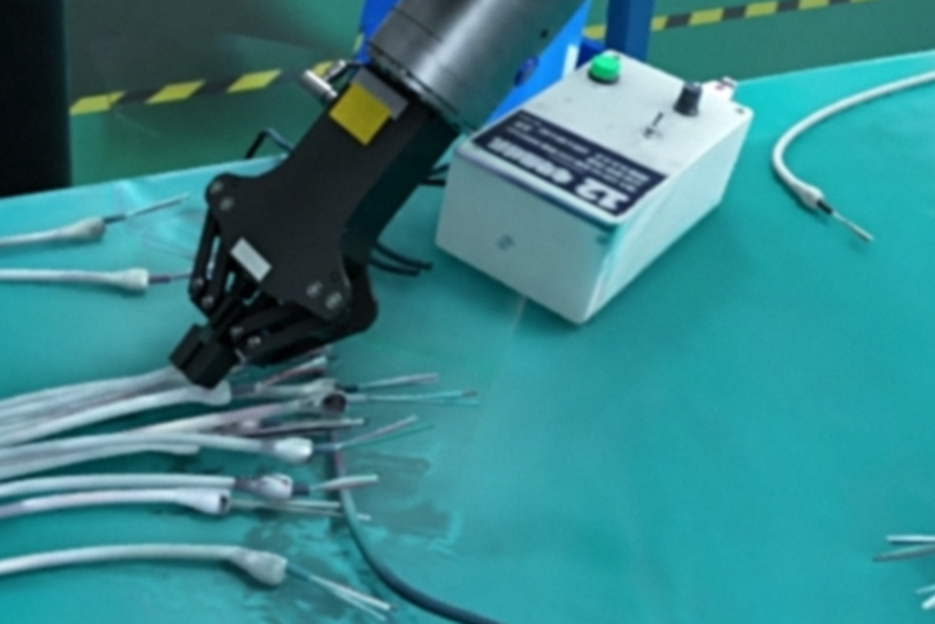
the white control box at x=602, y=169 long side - 6.0 in
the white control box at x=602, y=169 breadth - 4.2 in
